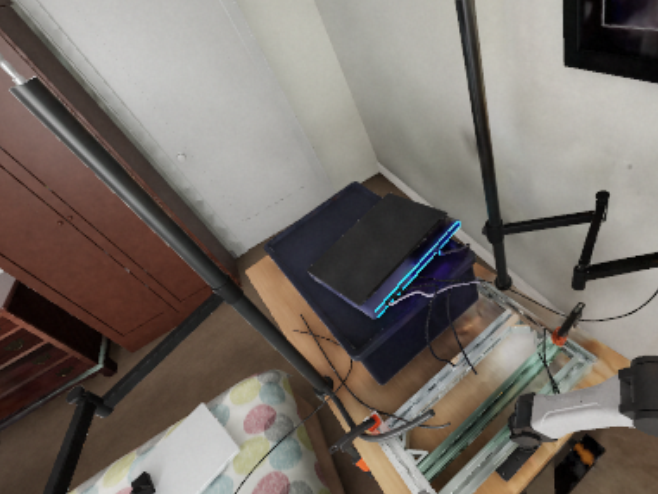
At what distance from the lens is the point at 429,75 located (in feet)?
5.129

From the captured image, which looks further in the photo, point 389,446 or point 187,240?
point 389,446

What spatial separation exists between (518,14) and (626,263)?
729 mm

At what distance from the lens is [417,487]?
2.502 ft

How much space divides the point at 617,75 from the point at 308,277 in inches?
35.80

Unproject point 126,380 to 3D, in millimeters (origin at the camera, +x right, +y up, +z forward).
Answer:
(-332, -231, 712)

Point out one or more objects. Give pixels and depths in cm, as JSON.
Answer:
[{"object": "storage tub lid", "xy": [344, 213], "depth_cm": 125.4}, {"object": "laptop", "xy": [398, 253], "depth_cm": 96.3}]

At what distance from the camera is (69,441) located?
0.627 m

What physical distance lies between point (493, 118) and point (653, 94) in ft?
2.017

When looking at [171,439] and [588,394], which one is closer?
[588,394]

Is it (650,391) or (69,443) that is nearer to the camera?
(650,391)

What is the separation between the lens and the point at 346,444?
866 millimetres

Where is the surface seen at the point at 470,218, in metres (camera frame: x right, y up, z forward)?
(0.812, 0.159, 1.981)

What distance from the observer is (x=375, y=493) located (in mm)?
1528

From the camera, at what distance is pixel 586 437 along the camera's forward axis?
1.204m

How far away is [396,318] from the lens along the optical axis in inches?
33.85

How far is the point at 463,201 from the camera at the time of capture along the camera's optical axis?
76.45 inches

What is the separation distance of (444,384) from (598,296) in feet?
2.735
